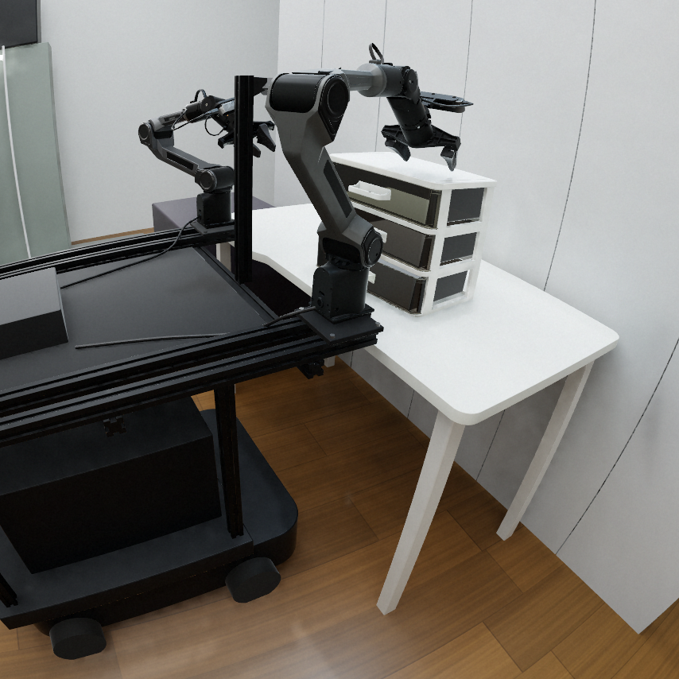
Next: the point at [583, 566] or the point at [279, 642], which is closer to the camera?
point at [279, 642]
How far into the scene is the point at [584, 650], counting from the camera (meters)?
1.029
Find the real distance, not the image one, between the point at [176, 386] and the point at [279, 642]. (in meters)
0.801
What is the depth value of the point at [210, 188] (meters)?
1.191
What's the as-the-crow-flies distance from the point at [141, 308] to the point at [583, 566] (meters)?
1.427
